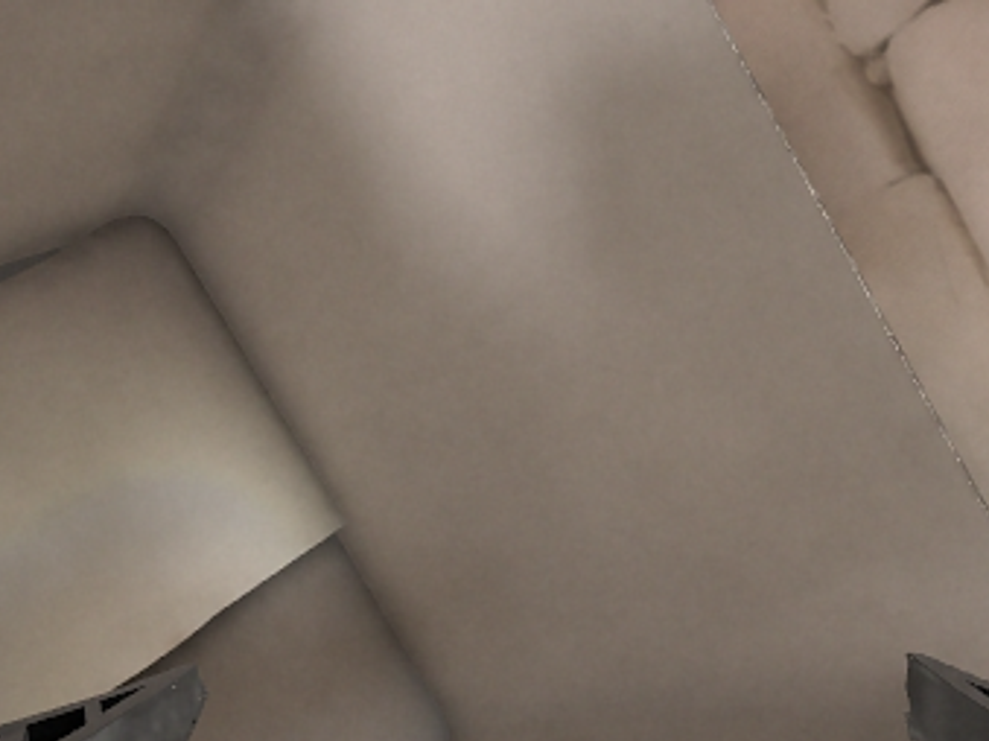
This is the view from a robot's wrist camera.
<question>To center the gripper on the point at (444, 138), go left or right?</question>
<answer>Left</answer>
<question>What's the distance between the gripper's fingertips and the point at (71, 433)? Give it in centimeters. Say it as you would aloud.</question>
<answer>Twenty-three centimetres</answer>
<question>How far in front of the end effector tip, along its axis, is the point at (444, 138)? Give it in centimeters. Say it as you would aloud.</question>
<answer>Fifteen centimetres</answer>
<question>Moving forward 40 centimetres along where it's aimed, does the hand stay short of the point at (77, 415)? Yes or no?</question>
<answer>No</answer>
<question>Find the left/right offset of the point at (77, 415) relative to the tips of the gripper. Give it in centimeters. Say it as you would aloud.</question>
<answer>Fourteen centimetres left</answer>
